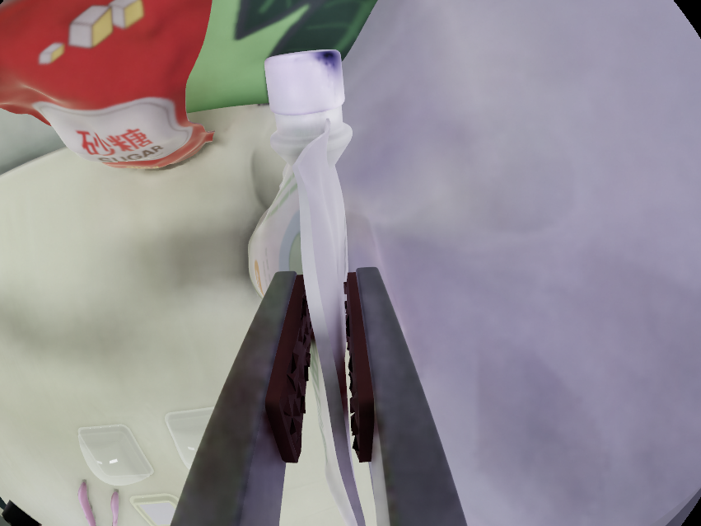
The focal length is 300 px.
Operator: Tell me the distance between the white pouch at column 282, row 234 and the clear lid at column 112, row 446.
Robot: 26.3 centimetres
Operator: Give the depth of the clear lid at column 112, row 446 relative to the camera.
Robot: 17.3 centimetres
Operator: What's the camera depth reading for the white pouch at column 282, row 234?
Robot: 15.1 centimetres
